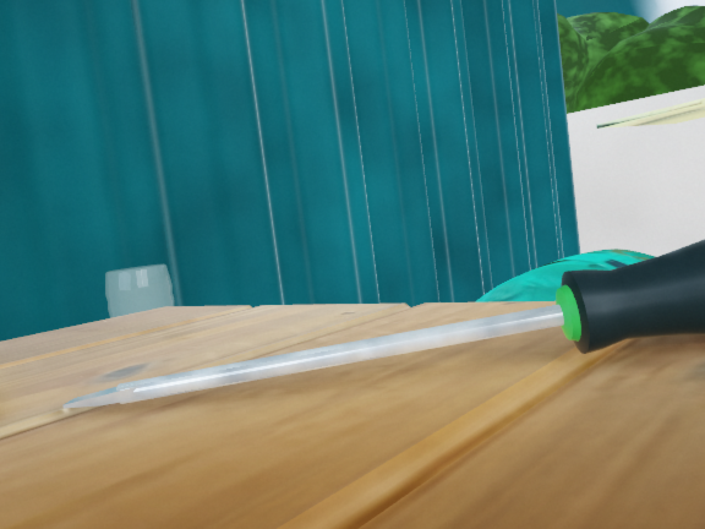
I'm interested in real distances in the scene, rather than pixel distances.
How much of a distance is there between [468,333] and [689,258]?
6.3 cm

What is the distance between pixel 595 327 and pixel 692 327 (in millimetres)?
27

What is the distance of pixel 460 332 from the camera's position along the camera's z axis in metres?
0.178

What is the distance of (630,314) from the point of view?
0.553ft

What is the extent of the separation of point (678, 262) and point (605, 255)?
73.8cm

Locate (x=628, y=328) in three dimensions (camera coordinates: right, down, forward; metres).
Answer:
(0.075, 0.017, 0.170)

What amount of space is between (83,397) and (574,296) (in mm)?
146

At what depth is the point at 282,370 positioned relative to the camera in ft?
0.598

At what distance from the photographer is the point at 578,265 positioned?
0.826 meters

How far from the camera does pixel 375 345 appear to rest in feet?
0.591

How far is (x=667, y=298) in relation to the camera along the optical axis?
0.167 meters

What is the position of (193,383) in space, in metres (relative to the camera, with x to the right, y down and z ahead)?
(-0.046, 0.035, 0.184)

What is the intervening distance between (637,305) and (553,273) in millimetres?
655

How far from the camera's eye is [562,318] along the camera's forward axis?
177mm

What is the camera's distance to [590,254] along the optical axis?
872 millimetres

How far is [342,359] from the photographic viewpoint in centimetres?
18.1

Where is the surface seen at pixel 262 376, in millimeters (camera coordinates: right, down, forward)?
(-26, 32, 183)
